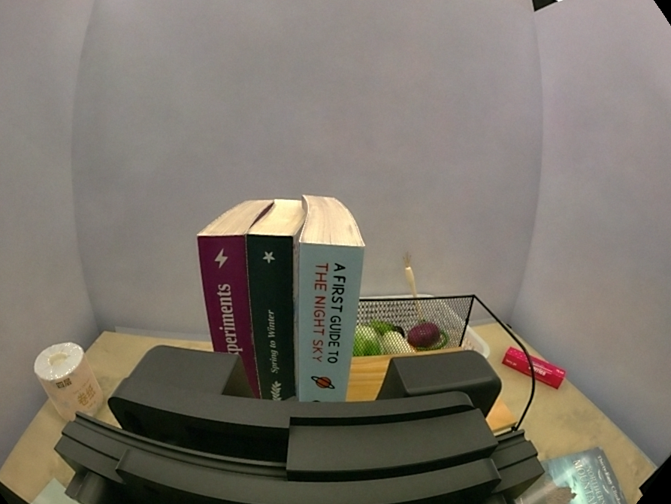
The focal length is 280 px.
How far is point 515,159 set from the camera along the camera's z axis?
0.606 m

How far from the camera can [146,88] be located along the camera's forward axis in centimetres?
42.4

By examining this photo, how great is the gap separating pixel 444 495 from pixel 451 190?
0.662 metres

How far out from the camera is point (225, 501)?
0.021 m

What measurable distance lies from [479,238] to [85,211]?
3.170 feet

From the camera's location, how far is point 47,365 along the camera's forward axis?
0.262 metres

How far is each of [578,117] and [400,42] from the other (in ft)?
1.576

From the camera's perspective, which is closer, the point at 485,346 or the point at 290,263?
the point at 290,263

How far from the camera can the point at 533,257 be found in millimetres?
675

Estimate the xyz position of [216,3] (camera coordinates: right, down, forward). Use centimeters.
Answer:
(-24.6, -52.3, 39.1)

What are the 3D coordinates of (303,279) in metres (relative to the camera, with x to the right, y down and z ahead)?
(-0.010, 0.009, 0.090)

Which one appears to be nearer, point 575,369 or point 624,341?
point 624,341

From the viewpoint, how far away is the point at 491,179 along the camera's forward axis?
24.23 inches

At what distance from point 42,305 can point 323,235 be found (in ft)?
2.156

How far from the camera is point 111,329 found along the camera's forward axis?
21.94 inches

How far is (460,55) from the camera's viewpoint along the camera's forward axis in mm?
508

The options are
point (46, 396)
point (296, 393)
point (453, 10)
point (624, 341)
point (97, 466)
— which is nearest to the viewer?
point (97, 466)
